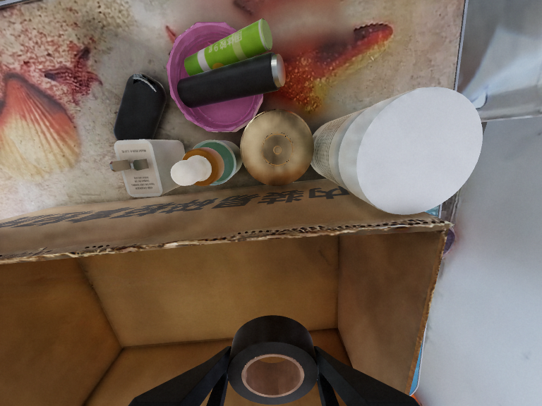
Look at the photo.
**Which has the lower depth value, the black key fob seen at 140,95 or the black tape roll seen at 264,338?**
black tape roll

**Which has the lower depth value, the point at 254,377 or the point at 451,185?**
point at 451,185

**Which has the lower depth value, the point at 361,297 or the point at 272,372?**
point at 272,372

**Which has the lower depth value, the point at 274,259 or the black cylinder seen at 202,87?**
black cylinder seen at 202,87

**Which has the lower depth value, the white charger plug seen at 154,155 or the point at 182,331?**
white charger plug seen at 154,155

